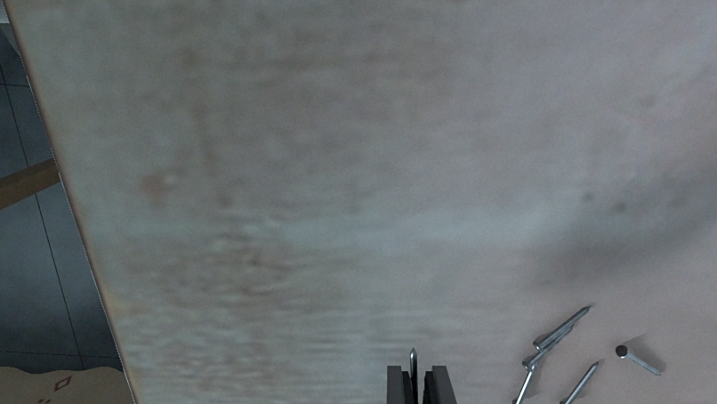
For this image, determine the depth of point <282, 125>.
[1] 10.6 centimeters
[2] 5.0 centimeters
[1]

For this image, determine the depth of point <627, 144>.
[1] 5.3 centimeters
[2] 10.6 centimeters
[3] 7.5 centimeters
[2]

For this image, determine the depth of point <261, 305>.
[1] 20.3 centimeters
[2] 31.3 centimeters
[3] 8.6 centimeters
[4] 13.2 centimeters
[4]

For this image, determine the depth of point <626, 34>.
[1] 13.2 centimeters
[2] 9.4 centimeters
[2]

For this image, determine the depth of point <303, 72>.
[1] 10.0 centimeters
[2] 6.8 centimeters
[1]

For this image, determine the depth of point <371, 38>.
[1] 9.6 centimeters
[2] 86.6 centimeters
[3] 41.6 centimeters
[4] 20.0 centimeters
[1]

